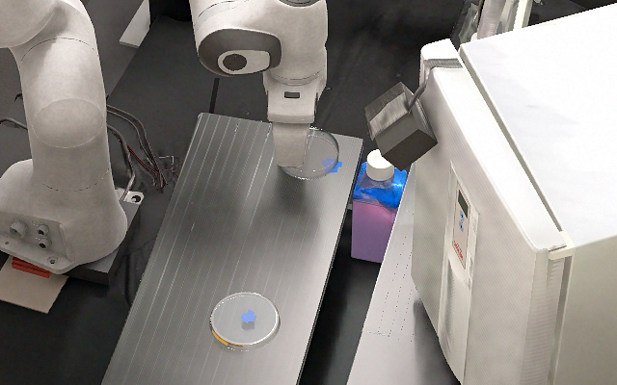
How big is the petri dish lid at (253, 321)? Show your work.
Physical span ≈ 9.6 cm
Edges: (209, 321), (280, 321)
Span in the image = 280 − 209 = 71 px
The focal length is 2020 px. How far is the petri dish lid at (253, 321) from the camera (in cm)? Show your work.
Depth = focal length × physical span / span in the image = 2020 × 9.6 / 71 = 273.1 cm
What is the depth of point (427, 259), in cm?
262.7
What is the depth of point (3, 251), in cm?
297.4
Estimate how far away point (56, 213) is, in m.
2.898
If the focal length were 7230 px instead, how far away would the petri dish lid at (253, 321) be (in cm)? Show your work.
Depth = focal length × physical span / span in the image = 7230 × 9.6 / 71 = 977.6 cm
